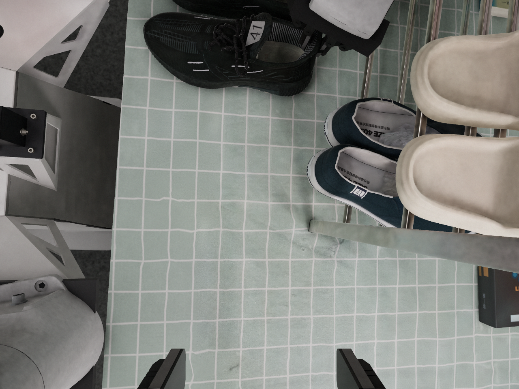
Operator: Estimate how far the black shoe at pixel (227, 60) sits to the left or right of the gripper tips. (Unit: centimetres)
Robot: 4.7 cm left
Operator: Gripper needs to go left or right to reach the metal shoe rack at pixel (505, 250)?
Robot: right
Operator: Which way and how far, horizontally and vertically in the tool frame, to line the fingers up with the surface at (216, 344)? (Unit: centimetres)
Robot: 6.9 cm left, 14.4 cm down
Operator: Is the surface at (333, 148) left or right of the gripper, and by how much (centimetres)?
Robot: 9.3 cm right
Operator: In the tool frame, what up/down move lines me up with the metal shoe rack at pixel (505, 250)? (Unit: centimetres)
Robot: 5.8 cm up
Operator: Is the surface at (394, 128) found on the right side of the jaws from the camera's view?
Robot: yes
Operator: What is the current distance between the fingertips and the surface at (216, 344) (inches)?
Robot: 14.3 in
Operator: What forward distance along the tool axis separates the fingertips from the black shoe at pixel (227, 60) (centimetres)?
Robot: 28.0 cm
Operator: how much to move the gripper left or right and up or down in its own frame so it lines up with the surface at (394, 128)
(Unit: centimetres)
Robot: 19.5 cm right, 18.9 cm up
